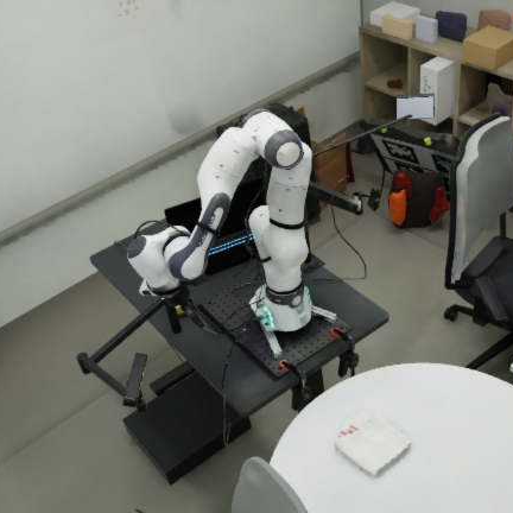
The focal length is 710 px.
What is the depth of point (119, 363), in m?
3.400
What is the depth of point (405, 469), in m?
1.994
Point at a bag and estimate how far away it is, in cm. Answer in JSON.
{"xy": [417, 197], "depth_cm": 382.3}
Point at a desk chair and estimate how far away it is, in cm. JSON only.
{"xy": [487, 159], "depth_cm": 281.5}
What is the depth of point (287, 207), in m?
2.011
